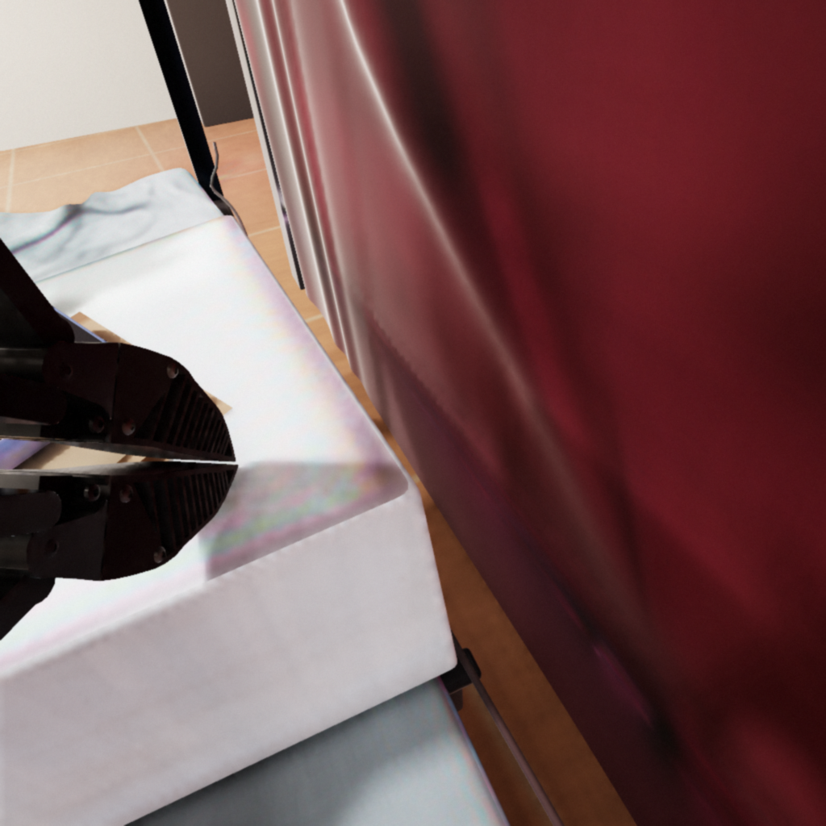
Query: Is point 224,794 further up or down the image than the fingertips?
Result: Down.
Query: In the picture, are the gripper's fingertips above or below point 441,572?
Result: Above.
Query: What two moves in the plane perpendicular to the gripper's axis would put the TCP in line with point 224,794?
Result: Left 1.1in and down 5.9in.
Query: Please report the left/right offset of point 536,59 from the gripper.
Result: Right 5.0in.
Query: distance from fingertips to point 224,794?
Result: 7.0in.
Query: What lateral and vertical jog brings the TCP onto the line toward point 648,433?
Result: Right 8.1in and up 0.9in.
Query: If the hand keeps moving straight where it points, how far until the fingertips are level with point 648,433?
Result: 9.5in.
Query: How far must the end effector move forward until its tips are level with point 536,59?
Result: 6.5in.
